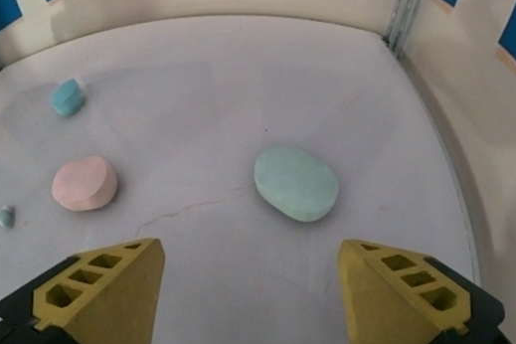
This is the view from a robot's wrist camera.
I'd like to know the width of the mint charging case at (277, 175). [m] Reply in plain English. Answer: Around 0.059 m across.
What distance is the pink charging case at (86, 177) from the camera at, in m? Reply in plain English. Answer: 0.151 m or so.
